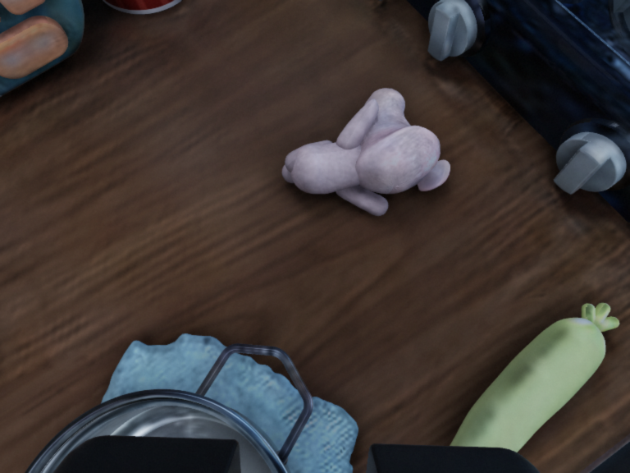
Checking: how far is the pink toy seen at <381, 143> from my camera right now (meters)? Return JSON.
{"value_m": 0.17}

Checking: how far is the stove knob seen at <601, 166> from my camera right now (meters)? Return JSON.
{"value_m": 0.17}

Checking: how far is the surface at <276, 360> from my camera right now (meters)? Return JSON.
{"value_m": 0.17}

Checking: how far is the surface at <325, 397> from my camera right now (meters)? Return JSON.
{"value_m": 0.17}

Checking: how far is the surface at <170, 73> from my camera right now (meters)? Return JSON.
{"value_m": 0.22}

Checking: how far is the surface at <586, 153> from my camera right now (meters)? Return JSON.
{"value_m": 0.16}

